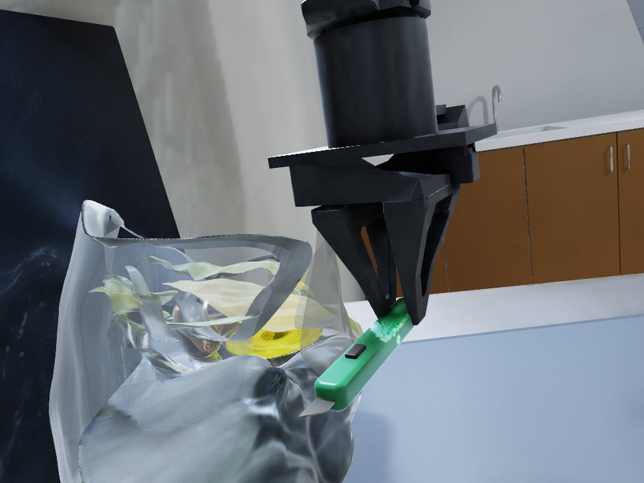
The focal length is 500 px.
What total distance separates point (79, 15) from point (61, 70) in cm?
12.2

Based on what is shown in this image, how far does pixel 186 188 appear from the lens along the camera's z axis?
73.3 centimetres

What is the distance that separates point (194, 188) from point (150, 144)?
180 millimetres

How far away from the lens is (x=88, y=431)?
0.852 ft

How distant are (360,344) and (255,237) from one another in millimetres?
81

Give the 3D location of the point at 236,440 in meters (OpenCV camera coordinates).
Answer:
(-0.041, 0.096, 0.241)

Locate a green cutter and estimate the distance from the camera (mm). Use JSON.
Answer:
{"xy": [340, 391], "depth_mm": 203}

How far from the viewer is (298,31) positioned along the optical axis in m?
1.880

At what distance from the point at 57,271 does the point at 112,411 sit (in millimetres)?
173

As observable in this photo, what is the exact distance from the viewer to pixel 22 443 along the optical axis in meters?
0.332

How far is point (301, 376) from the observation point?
12.37 inches

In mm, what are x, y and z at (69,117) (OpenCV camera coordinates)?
(-227, -112, 446)

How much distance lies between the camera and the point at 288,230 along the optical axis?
1313 millimetres

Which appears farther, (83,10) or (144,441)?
(83,10)

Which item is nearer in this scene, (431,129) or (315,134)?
(431,129)

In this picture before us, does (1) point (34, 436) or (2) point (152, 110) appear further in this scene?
(2) point (152, 110)

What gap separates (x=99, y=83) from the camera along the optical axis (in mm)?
502

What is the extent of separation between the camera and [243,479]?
0.236 metres
